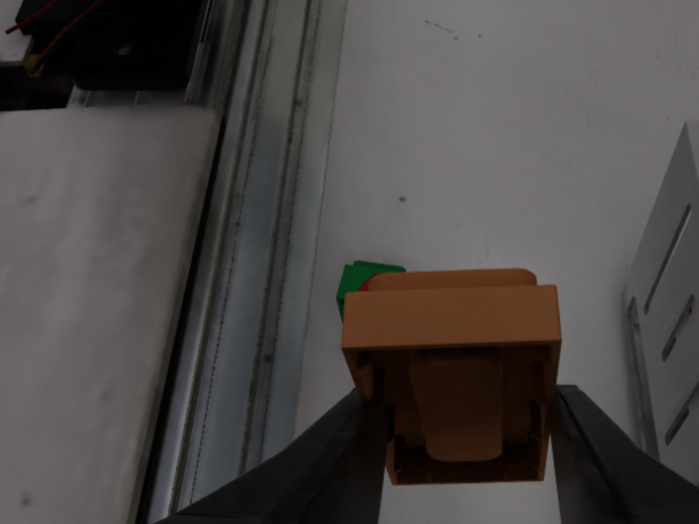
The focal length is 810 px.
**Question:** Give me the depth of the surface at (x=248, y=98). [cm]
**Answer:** 55 centimetres

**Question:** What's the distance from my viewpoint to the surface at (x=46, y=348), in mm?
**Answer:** 425 millimetres

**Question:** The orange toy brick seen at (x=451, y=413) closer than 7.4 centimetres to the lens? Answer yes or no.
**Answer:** no

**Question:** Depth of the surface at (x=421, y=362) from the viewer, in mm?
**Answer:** 125 millimetres

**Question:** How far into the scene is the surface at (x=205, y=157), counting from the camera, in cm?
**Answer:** 48 centimetres

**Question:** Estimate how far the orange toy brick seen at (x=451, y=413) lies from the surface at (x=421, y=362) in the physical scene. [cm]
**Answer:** 2 centimetres

